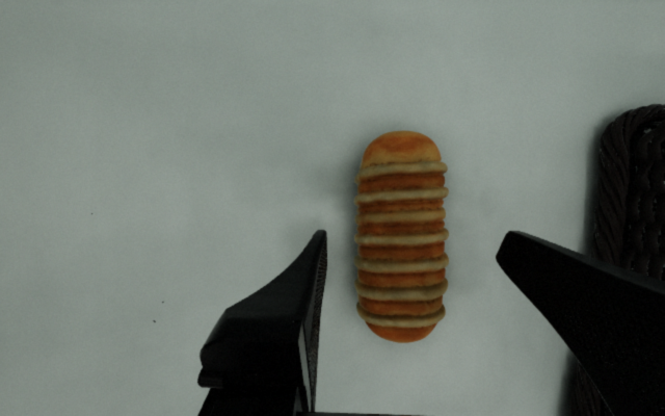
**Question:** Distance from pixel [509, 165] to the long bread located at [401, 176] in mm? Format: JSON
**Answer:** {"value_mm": 103}

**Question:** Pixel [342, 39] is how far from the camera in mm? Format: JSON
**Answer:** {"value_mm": 160}

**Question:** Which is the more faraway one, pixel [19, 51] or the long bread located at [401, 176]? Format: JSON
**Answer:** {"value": "pixel [19, 51]"}

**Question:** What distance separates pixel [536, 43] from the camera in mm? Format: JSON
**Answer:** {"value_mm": 154}

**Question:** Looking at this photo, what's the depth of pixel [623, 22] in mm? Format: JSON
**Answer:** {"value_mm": 152}

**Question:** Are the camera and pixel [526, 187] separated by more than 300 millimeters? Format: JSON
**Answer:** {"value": false}

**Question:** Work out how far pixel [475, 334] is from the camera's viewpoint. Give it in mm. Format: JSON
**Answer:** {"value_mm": 157}

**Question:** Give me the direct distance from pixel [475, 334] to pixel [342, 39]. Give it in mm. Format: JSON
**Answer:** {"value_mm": 263}

